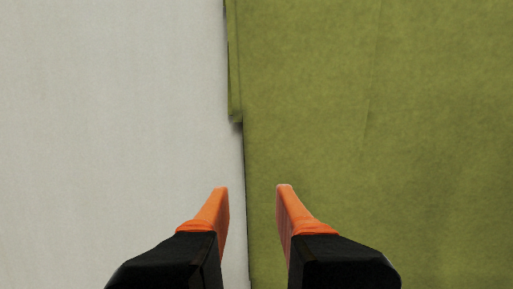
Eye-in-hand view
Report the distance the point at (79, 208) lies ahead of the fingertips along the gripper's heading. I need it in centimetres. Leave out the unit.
5.1
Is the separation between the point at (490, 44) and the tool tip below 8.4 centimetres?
No
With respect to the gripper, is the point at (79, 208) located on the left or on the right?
left
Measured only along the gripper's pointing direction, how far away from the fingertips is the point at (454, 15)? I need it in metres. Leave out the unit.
0.028
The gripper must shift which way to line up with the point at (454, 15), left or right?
right
